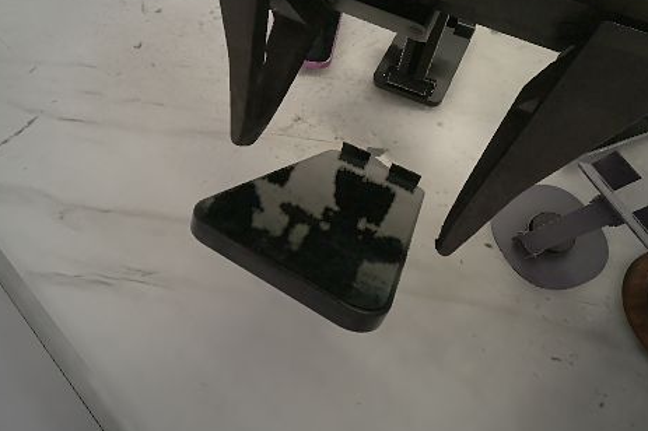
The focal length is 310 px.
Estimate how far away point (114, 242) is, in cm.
27.1
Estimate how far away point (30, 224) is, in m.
0.282
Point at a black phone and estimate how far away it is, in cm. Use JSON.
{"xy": [337, 267], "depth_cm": 9.8}
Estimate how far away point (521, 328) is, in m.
0.230
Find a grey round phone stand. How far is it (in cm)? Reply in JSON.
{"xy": [571, 230], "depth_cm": 21.0}
